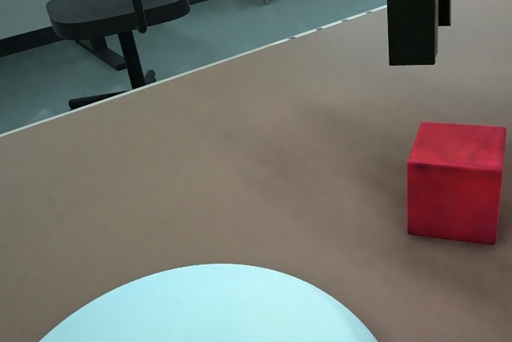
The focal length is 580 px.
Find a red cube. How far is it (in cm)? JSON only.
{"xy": [456, 209], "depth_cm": 31.8}
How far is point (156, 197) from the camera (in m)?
0.40
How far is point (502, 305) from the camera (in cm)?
28.6
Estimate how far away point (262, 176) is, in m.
0.41
